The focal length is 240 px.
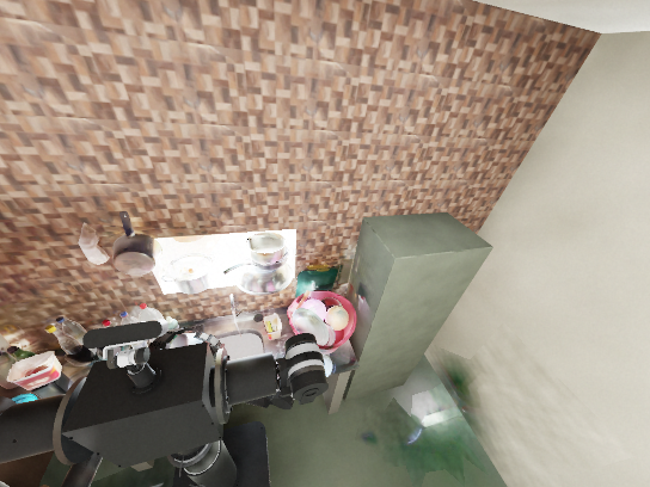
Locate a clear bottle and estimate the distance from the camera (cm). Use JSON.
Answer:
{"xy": [63, 339], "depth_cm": 125.4}

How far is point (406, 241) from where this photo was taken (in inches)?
50.35

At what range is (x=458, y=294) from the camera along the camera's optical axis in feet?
4.972

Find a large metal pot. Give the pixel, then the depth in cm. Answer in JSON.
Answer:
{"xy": [200, 283], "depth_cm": 141.8}

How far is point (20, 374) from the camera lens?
3.699 ft

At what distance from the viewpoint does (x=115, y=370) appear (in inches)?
26.10

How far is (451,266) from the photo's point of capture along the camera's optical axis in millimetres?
1313

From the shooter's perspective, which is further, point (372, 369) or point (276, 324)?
point (372, 369)

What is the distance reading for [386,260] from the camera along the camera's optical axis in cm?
122.8

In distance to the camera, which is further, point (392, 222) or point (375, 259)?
point (392, 222)

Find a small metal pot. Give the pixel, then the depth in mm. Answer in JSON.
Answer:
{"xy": [273, 253], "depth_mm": 1415}

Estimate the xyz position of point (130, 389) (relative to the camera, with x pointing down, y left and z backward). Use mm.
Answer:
(389, 500, -621)

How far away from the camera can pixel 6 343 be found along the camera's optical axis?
4.117 ft

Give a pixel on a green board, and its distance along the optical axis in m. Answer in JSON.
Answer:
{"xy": [320, 275], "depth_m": 1.647}

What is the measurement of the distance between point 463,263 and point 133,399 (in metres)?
1.487

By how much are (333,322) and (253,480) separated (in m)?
1.026

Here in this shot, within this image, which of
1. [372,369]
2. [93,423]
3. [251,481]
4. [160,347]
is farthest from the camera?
[372,369]

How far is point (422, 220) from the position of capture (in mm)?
1496

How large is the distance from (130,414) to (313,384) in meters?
0.471

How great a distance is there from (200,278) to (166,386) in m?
0.829

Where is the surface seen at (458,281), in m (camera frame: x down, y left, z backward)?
(0.242, -0.820, -1.422)
